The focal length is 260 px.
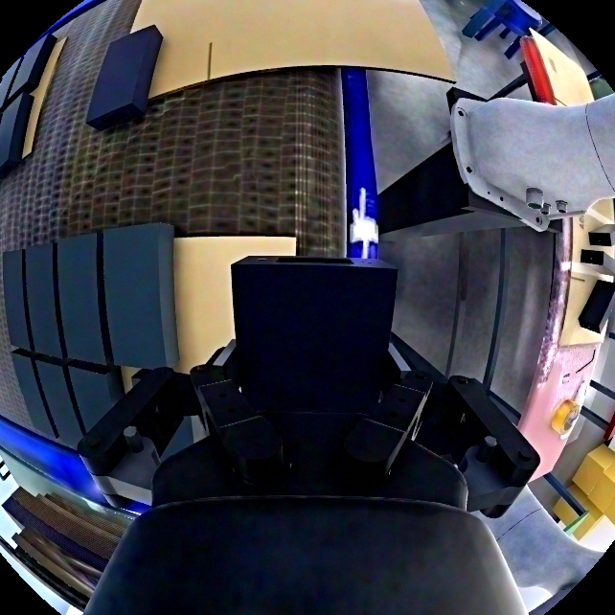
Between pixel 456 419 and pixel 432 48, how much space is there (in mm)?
446

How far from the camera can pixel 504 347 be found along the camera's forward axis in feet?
3.947

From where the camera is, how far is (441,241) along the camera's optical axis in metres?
1.088

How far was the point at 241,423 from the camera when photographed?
0.202ft

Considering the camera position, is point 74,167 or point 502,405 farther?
point 502,405

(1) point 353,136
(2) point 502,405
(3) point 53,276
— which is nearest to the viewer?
(3) point 53,276

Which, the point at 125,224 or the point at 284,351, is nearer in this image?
the point at 284,351

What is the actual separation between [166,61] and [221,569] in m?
0.443

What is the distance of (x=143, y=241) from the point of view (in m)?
0.223

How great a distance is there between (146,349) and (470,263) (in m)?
1.325

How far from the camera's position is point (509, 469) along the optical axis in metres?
0.049

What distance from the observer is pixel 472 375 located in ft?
4.013

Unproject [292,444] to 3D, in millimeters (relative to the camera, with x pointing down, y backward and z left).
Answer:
(37, -66, 4)

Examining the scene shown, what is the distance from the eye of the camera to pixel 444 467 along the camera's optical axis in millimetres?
54

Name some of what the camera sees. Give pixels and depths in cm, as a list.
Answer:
- dark blue-grey box (150, 267): 22.9 cm
- yellow tape roll (560, 421): 47.6 cm

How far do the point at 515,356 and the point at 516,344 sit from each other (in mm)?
81

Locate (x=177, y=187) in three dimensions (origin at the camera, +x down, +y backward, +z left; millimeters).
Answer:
(-137, -253, 146)

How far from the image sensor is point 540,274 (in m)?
1.133
